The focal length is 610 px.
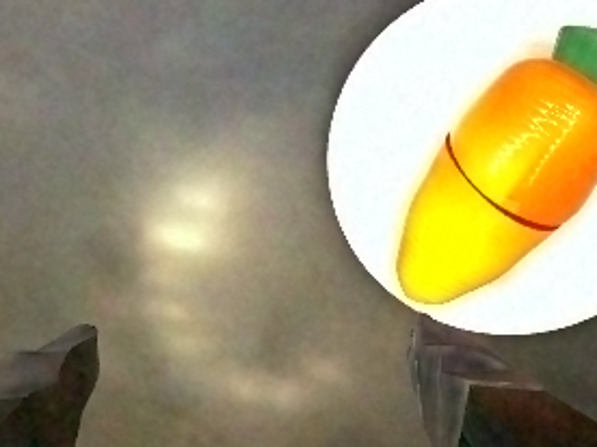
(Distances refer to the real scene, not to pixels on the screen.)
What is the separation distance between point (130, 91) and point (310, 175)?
6.1 cm

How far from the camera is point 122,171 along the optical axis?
0.610 ft

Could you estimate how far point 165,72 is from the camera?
0.587ft

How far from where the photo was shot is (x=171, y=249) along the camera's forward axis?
19.0 centimetres

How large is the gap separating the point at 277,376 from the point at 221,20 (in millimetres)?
111

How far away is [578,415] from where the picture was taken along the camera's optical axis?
0.316 feet

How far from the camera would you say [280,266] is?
0.622 feet

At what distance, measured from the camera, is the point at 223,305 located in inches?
7.61

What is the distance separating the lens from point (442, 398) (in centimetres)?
11.3

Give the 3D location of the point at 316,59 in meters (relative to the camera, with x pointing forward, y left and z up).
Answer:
(0.176, -0.005, 0.050)

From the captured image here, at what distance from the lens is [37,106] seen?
18.3 centimetres

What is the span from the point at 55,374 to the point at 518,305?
0.412ft

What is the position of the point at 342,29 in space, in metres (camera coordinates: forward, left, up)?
(0.174, -0.013, 0.058)
